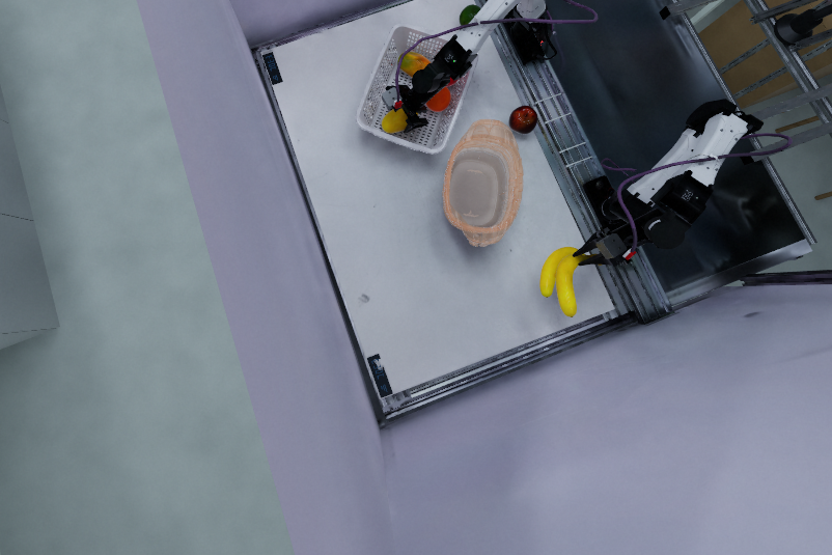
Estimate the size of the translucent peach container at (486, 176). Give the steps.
Physical span ≈ 34.2 cm
Edges: (475, 246), (491, 119)
Span in the image = √((491 - 475)² + (246 - 119)²) = 128 px
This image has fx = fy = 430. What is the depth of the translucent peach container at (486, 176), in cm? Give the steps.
Depth = focal length · physical span / span in the image = 430 · 34.2 / 128 = 114.9 cm
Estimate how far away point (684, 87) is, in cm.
130.9
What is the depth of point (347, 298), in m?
1.214
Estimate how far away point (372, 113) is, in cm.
131.1
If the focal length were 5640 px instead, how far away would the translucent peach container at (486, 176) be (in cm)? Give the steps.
Depth = focal length · physical span / span in the image = 5640 · 34.2 / 128 = 1506.9 cm
